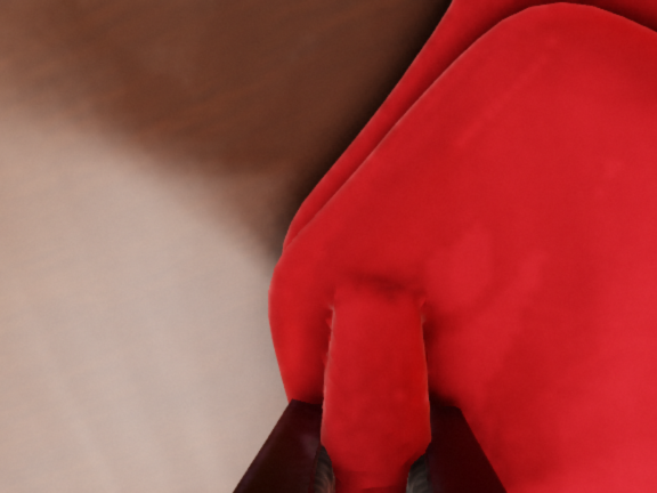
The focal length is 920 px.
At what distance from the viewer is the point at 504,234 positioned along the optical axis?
0.079m

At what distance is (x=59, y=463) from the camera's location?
125 millimetres

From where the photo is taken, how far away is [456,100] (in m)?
0.075

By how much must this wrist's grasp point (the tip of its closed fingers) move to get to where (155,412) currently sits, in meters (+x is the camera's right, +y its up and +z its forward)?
(-0.027, -0.001, 0.016)

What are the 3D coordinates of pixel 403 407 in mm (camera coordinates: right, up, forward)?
(6, -14, 79)

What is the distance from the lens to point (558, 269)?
0.263 ft

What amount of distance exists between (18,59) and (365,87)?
35 millimetres

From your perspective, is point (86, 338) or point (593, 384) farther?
point (86, 338)

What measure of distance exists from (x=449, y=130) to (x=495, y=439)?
34mm

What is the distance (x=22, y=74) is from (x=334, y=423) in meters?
0.047

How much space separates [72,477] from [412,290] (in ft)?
0.218

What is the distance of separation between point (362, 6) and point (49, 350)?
58mm

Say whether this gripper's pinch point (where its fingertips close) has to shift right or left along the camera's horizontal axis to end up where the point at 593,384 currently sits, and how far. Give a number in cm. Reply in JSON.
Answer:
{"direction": "right", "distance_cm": 2.0}

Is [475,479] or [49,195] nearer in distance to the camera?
[475,479]

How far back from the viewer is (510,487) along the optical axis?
0.096 metres

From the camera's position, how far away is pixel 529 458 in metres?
0.093

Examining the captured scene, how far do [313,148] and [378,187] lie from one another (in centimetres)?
1.8

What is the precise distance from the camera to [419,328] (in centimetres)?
8.2

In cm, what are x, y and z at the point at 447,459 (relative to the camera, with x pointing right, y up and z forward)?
(1.0, -1.8, 7.9)

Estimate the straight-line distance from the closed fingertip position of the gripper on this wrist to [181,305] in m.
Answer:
0.026

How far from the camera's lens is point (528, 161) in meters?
0.075

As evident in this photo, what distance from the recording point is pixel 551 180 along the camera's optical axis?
0.249ft

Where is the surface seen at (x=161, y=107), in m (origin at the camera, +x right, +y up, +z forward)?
(-0.017, 0.014, 0.094)

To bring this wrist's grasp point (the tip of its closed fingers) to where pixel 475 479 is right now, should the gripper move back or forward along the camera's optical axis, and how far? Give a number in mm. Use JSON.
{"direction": "back", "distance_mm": 27}
